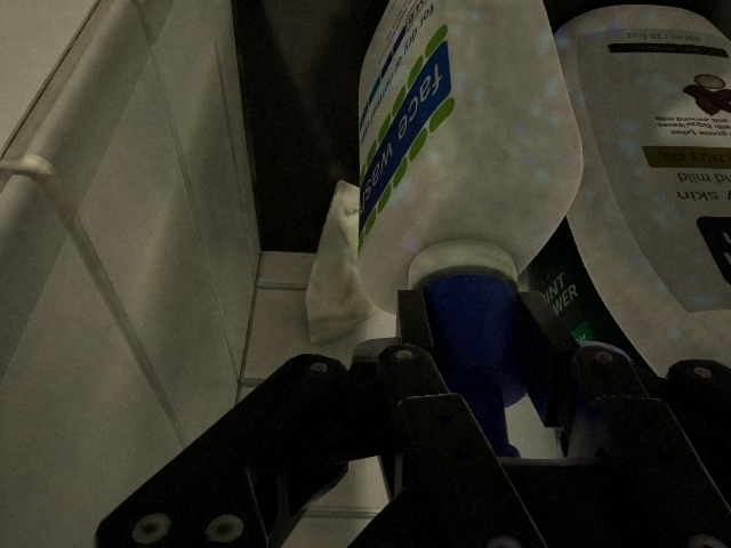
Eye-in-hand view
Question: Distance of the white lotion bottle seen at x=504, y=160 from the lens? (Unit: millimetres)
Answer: 152 millimetres

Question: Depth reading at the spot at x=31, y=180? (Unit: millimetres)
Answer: 115 millimetres

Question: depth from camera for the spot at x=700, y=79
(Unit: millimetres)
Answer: 240 millimetres

